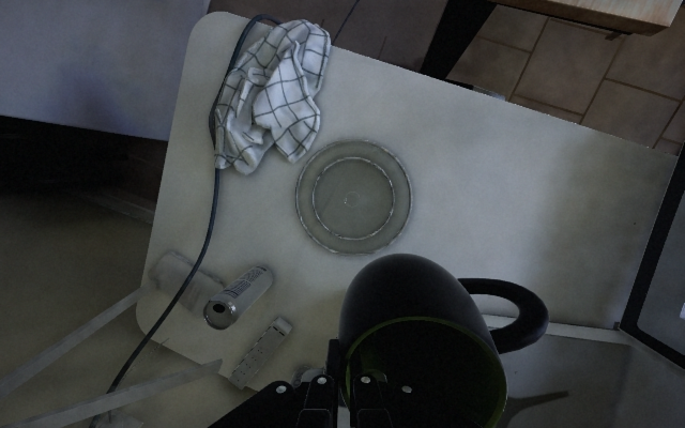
Q1. How far is the round glass plate near (334, 209) from me, looking through this camera, in m?
A1. 0.490 m

Q2. how far is the round glass plate near (334, 209) from the silver can near (238, 299) in real life
Measure in m.
A2. 0.239 m

Q3. How far from the camera would you say point (675, 32) is, in m?
A3. 0.963 m

Q4. What's the camera's distance to the long white bar near (276, 329), in m?
A4. 0.534 m

Q5. What depth does the camera see the checked white towel near (271, 91) at, in m?
A5. 0.424 m

Q6. From this vantage point, how far off is the silver can near (238, 299), in m?
A6. 0.416 m

Q7. Could you estimate how far point (339, 2) is from the camera, in m?
A7. 1.116 m

Q8. How much distance separates the camera from point (634, 345), in m?
A8. 0.412 m

